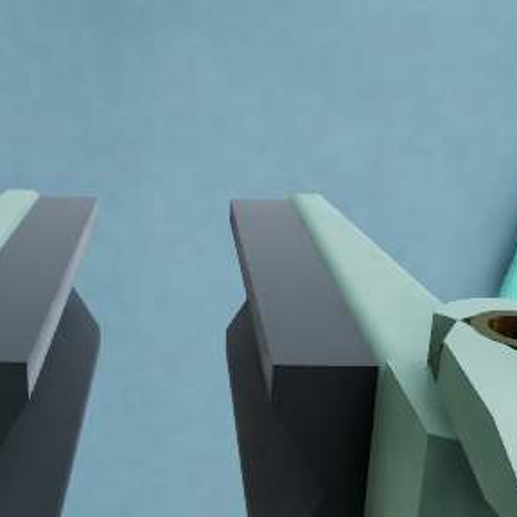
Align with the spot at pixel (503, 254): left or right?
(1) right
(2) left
1

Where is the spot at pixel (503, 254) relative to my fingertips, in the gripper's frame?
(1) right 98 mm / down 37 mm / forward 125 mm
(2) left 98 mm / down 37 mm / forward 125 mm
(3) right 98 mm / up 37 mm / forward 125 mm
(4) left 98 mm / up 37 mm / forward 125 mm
1

